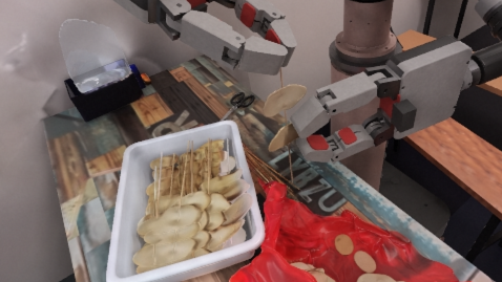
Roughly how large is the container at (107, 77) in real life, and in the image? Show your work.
Actual span ≈ 27.7 cm
Edges: (72, 19), (113, 111)
Apparent span = sqrt((113 - 72)^2 + (111 - 19)^2) = 101 px
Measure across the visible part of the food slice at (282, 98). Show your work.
Actual span ≈ 6.8 cm
Edges: (262, 108), (306, 88)
Apparent span = sqrt((306 - 262)^2 + (108 - 88)^2) = 48 px
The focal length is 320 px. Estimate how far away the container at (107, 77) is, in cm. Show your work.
Depth = focal length * actual span / apparent span = 320 * 27.7 / 101 = 87.8 cm
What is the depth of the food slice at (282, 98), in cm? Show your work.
Depth = focal length * actual span / apparent span = 320 * 6.8 / 48 = 45.3 cm
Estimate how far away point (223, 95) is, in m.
0.961
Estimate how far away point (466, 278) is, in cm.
51.3
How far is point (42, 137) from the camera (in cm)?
99.0
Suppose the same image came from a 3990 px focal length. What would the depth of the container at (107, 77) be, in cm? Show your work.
Depth = focal length * actual span / apparent span = 3990 * 27.7 / 101 = 1094.3 cm
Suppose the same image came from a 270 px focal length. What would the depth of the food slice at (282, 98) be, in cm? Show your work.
Depth = focal length * actual span / apparent span = 270 * 6.8 / 48 = 38.2 cm
